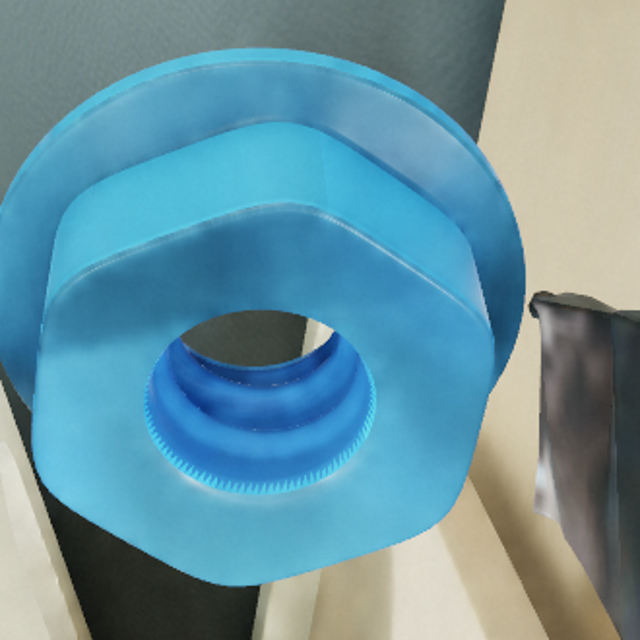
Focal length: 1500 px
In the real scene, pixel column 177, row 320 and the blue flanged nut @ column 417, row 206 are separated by 0.6 in, point to point.
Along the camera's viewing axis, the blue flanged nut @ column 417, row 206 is 3.5 in out.
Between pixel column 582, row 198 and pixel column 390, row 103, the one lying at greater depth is pixel column 582, row 198.
